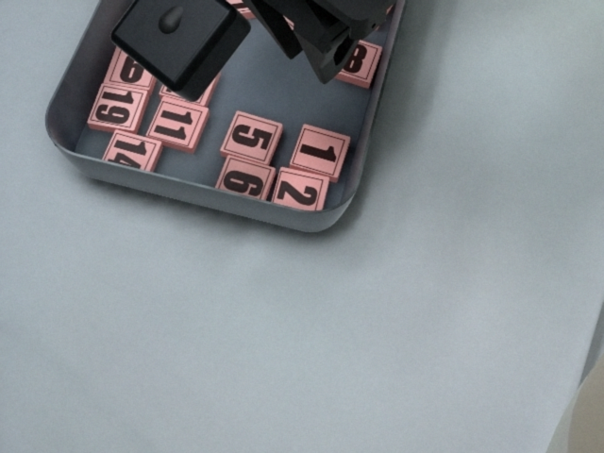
required jaw opening for the number tile at (252,142): 0.03m
required jaw opening for the pink number tile at (312,157): 0.03m
the pink number tile at (312,157) distance from lens: 0.52m
measured distance the pink number tile at (312,157) to the number tile at (252,142): 0.04m
